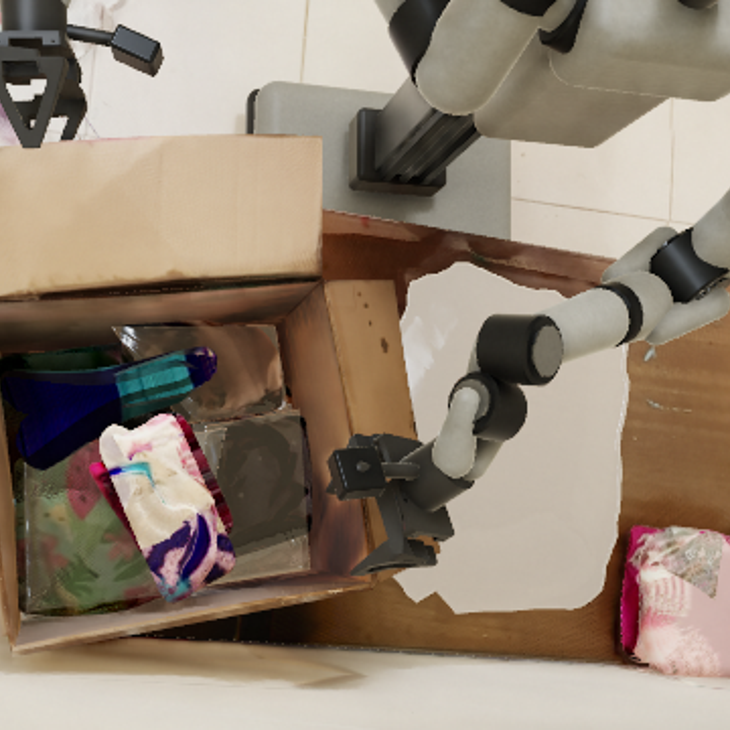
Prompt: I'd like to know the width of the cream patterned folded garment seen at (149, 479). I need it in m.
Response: I'd say 0.08 m.

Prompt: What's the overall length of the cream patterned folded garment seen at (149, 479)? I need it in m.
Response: About 0.17 m.

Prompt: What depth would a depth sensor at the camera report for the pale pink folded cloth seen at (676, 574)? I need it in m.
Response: Roughly 1.68 m.

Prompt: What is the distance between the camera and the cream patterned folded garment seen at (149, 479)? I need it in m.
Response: That's 1.21 m.

